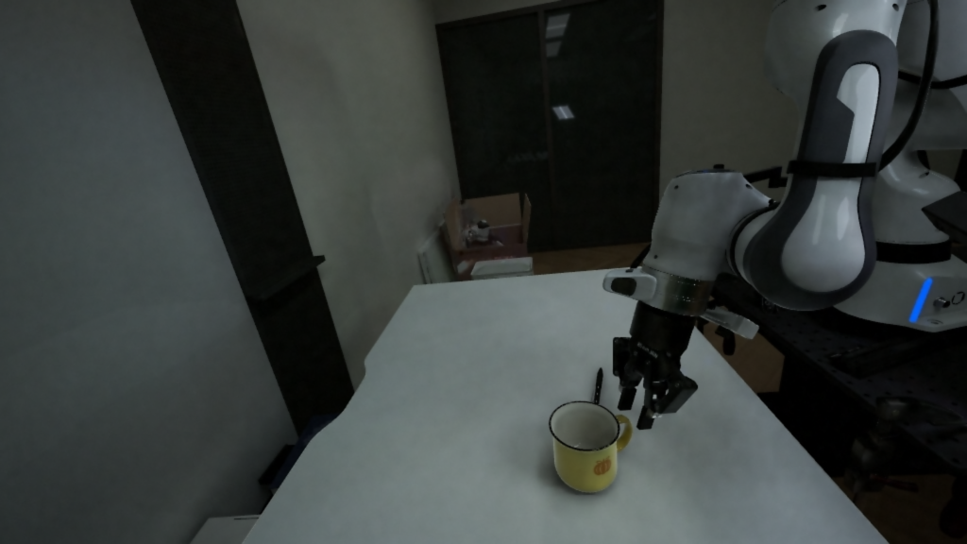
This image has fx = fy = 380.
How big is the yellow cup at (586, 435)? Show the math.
True size: about 11.8 cm
Opposite edges: (567, 484), (599, 405)
Size in pixels = sqrt((599 - 567)^2 + (484 - 405)^2) = 85 px
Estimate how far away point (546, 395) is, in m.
0.728
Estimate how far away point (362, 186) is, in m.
1.638
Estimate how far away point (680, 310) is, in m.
0.466
